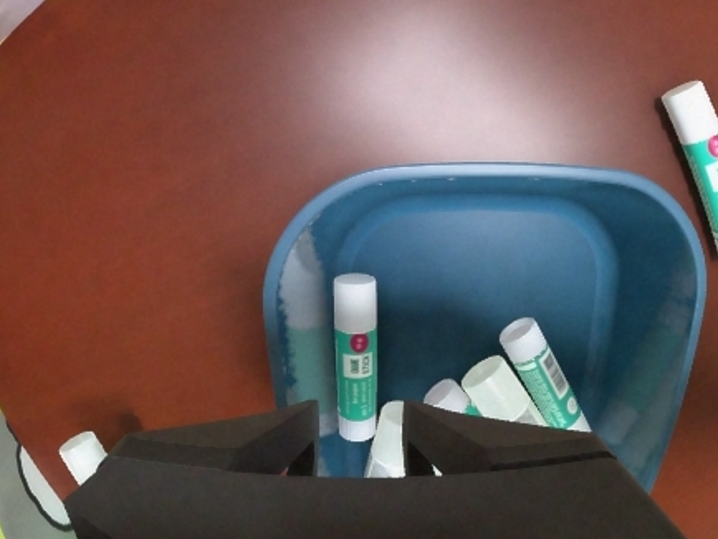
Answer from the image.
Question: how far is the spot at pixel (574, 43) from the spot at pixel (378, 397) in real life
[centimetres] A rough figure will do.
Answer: About 20 centimetres.

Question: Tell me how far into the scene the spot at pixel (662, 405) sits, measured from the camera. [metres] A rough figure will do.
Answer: About 0.15 metres.

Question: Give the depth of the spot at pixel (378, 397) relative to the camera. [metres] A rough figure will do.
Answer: About 0.22 metres.

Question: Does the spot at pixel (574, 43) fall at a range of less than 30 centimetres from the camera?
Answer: Yes.

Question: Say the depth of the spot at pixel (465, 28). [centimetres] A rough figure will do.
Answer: About 17 centimetres.

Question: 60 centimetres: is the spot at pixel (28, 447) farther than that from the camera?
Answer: No.

